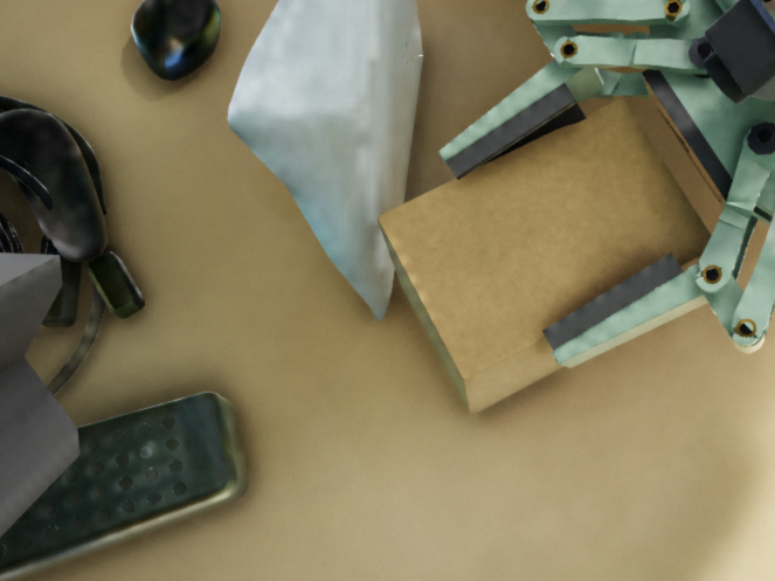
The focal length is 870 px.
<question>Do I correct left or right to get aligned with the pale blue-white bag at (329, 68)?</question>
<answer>Left.</answer>
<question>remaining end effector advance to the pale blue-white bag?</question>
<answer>Around 15.3 centimeters.</answer>
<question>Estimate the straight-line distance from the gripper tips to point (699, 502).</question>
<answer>Around 27.9 centimeters.</answer>
